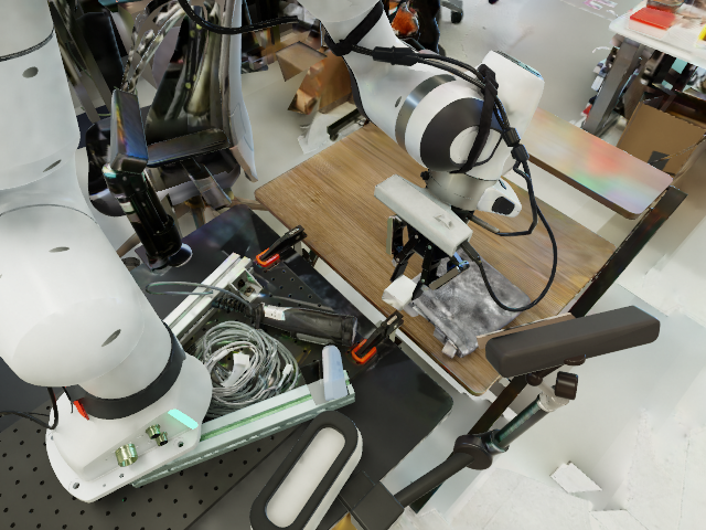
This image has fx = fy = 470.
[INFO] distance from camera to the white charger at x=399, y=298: 706 millimeters
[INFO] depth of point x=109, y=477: 604 millimeters
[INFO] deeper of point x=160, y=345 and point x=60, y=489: Point x=60, y=489
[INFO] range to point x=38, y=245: 349 millimeters
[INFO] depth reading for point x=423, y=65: 514 millimeters
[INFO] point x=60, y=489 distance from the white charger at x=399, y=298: 553 millimeters
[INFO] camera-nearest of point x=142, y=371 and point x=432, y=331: Point x=142, y=371
